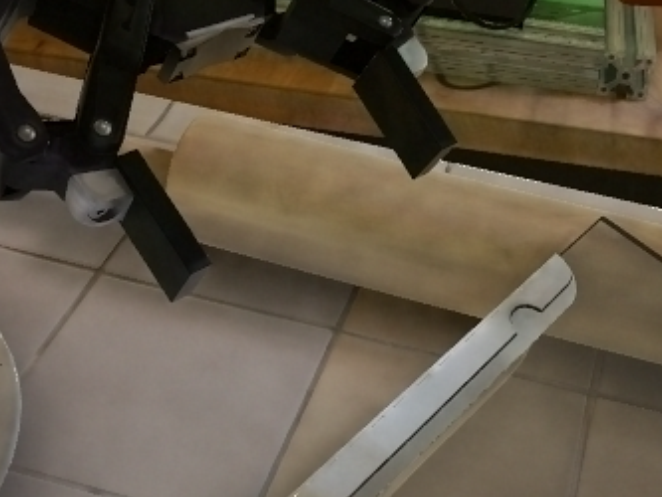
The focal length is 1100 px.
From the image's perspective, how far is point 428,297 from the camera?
0.47 meters

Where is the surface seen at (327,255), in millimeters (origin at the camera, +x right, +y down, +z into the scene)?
(-1, 3, 473)

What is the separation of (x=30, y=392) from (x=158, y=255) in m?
0.17

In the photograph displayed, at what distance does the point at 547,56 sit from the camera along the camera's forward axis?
820 millimetres

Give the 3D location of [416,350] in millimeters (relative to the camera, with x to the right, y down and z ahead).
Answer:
(37, 44, 470)

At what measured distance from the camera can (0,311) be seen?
1.568ft

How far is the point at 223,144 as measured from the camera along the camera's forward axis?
19.00 inches

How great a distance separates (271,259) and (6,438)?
5.75 inches

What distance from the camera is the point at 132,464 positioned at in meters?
0.42

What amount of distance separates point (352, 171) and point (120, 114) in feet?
0.61

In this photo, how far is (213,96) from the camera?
0.84 meters

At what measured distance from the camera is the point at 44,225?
1.720 feet

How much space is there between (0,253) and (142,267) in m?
0.06

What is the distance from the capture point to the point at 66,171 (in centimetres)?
29.2

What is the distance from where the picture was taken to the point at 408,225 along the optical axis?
1.503 feet

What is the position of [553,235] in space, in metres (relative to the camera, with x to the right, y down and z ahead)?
(0.091, -0.005, 0.447)
